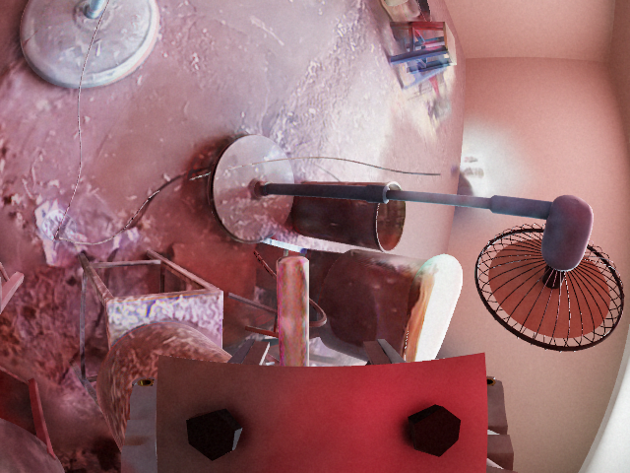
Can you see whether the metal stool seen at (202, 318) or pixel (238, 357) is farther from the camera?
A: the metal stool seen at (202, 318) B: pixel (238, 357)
A
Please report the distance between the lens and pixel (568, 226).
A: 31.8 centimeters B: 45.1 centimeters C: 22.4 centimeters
B
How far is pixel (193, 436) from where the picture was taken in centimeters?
1.6 centimeters
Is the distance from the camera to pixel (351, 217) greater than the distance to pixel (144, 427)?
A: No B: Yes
B
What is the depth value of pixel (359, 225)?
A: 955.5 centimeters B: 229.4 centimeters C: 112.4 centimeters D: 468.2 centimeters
C
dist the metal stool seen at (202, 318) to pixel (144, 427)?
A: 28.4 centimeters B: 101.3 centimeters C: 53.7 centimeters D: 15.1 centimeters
C
